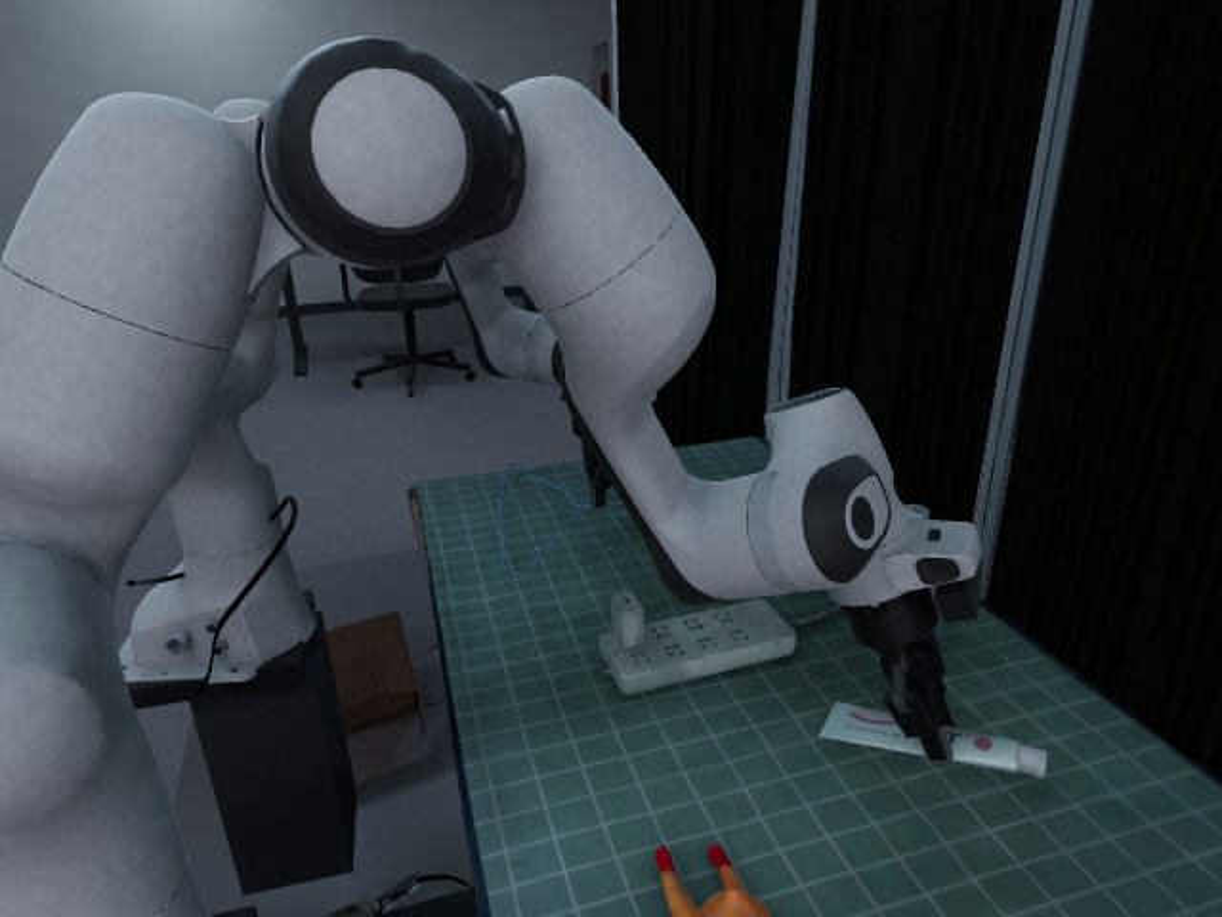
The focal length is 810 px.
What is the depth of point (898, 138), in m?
1.34
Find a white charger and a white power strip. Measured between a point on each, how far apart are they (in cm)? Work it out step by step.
White charger: at (625, 614), depth ≈ 93.5 cm
White power strip: at (678, 660), depth ≈ 93.0 cm
Gap in the image plane ≈ 8.0 cm
Depth gap = 93.5 - 93.0 = 0.5 cm
Total distance = √(gap in the image plane² + depth gap²) = √(8.0² + 0.5²) = 8.0 cm
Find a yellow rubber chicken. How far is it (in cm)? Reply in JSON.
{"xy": [678, 900], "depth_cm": 64.6}
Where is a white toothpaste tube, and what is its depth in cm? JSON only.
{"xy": [842, 723], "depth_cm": 77.1}
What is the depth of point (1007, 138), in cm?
115.6
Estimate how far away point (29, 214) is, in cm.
37.8
